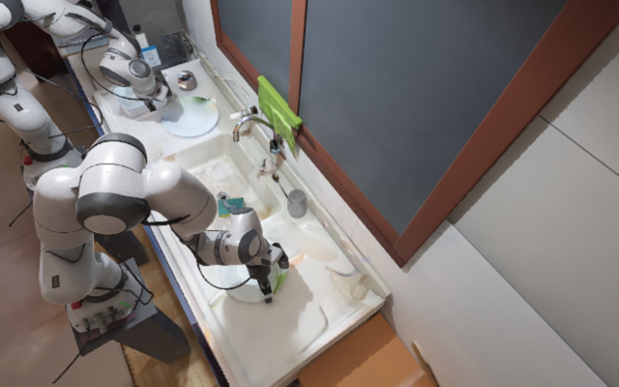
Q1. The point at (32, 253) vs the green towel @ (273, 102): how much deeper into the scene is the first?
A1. ~0.89 m

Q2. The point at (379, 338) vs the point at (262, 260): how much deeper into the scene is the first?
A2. ~0.23 m

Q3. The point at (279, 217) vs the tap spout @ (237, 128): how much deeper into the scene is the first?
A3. ~0.18 m

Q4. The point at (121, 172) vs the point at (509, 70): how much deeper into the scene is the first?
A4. ~0.15 m

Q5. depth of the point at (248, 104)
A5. ~1.53 m

